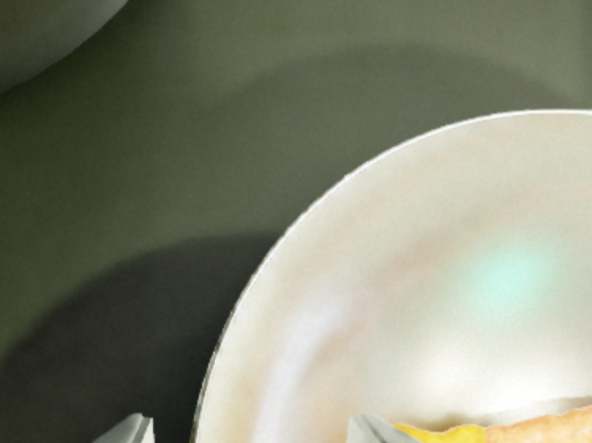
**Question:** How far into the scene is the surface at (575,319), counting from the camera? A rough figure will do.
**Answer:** 21 cm

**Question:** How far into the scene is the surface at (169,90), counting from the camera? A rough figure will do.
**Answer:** 23 cm

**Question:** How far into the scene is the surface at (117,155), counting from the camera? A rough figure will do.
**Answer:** 22 cm

